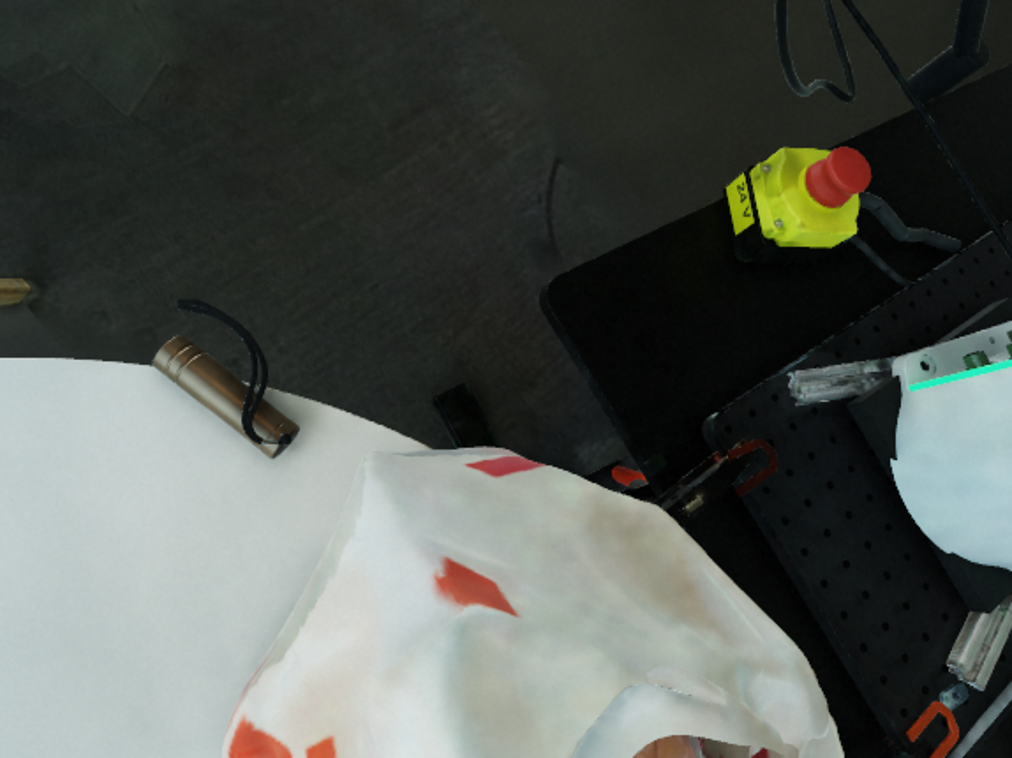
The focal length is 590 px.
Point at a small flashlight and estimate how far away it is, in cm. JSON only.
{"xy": [270, 425], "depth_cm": 34.3}
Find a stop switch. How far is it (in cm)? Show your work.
Position in the image: (766, 221)
Edges: (795, 148), (799, 262)
Size in pixels = sqrt((799 - 795)^2 + (262 - 148)^2) = 114 px
True size: about 9.3 cm
Distance from the camera = focal length * true size / size in pixels = 590 * 9.3 / 114 = 48.1 cm
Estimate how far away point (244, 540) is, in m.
0.35
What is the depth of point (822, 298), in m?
0.50
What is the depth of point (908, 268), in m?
0.54
